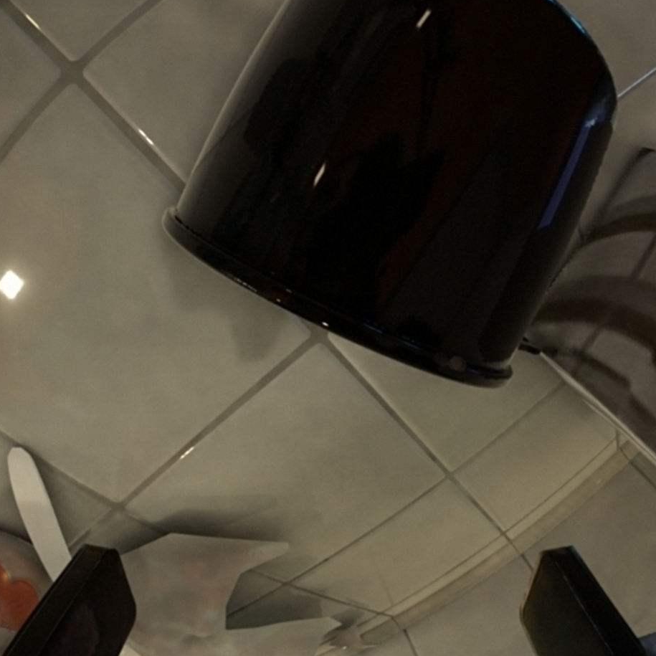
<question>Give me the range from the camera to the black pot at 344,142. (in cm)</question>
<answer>4.6 cm</answer>
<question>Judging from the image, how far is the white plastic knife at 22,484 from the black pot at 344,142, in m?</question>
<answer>0.161 m</answer>
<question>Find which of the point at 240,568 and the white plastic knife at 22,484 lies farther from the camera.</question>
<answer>the point at 240,568</answer>
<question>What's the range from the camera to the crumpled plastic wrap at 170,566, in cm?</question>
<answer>15.2 cm</answer>
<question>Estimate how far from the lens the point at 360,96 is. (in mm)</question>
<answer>45 mm</answer>
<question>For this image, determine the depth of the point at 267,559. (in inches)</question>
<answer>6.4 in</answer>
